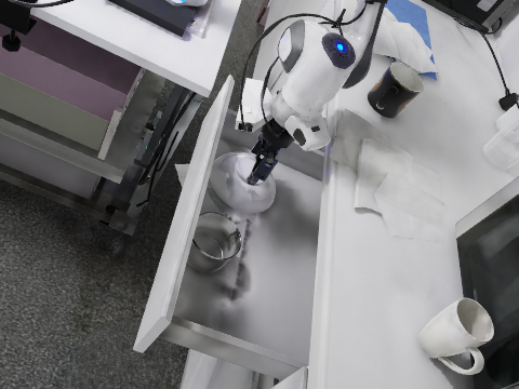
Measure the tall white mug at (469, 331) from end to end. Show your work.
Actual size ≈ 10.4 cm
Edge pixels: (440, 360), (488, 313)
Size in the image = √((488 - 440)² + (360 - 313)²) = 67 px
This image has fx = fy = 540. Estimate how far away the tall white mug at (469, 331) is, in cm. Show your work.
Depth = focal length · actual size / size in the image = 540 · 10.4 / 67 = 83.8 cm
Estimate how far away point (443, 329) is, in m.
0.809
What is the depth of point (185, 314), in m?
0.940
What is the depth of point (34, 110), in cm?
147.6
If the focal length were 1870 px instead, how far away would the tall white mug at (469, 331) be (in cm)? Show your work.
Depth = focal length · actual size / size in the image = 1870 · 10.4 / 67 = 290.3 cm
